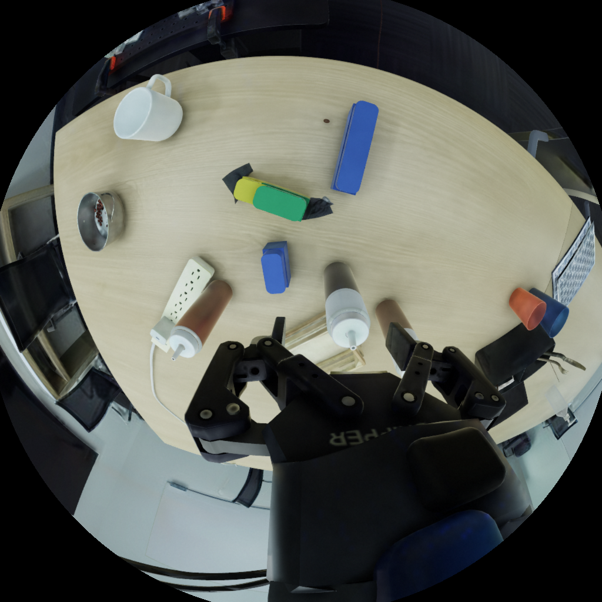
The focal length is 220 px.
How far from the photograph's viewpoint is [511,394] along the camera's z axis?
43.4 centimetres

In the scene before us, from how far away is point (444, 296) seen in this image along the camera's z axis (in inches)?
14.08

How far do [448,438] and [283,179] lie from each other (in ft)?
1.07

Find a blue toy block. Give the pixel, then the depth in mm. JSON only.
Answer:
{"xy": [278, 283], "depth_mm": 299}

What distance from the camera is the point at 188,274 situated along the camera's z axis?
334 mm

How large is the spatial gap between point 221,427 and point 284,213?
0.22m

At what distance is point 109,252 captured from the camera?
13.45 inches

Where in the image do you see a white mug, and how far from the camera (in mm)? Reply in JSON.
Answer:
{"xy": [161, 121], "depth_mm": 179}

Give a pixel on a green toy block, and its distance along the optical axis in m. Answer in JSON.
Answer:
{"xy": [276, 197], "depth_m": 0.223}

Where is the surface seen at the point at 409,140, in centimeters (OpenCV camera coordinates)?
(16.1, -23.8, 23.0)

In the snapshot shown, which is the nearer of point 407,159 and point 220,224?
point 407,159

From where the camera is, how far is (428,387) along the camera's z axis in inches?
19.66

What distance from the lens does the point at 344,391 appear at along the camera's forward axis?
7.4cm

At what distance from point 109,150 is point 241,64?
0.30 meters

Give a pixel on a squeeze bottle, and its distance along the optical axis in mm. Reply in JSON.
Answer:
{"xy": [348, 293], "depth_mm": 245}

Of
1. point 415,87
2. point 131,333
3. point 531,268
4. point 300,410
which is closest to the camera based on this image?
point 300,410

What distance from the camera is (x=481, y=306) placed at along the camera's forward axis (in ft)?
1.19

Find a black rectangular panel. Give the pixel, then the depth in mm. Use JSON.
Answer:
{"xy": [60, 299], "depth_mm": 680}

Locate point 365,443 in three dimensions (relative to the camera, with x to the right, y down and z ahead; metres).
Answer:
(0.014, 0.031, 0.038)

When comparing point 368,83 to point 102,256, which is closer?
point 368,83

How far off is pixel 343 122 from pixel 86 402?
206.1 centimetres

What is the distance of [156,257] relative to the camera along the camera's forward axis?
13.71 inches
